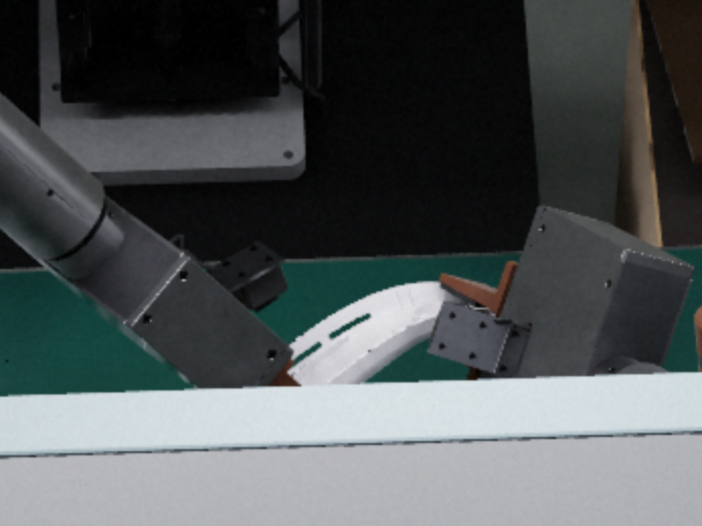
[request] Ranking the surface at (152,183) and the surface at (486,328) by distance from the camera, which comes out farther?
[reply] The surface at (152,183).
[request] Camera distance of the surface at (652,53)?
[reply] ~3.21 meters.
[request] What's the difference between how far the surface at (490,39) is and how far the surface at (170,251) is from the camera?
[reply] ~0.92 meters.
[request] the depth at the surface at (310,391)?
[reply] ~2.12 meters.
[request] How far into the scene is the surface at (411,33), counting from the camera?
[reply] ~3.26 meters.
